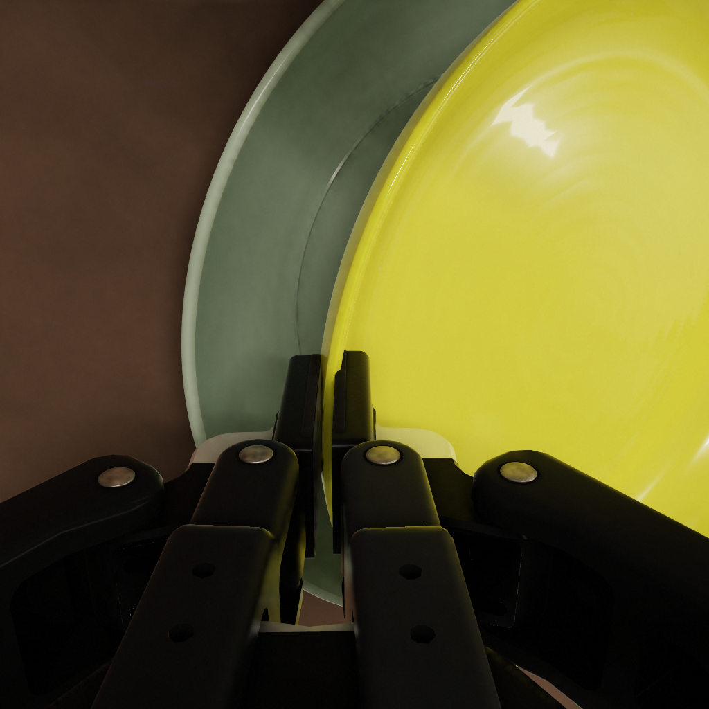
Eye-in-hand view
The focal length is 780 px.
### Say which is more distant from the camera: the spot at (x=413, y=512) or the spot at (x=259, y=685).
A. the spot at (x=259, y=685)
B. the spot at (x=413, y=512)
B

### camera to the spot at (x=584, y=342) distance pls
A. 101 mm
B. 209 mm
B

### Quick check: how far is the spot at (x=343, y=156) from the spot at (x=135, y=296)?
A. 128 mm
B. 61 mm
B

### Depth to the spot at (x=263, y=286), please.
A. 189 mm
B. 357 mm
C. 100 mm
A

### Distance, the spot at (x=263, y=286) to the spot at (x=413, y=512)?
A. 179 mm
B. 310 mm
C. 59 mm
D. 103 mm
D

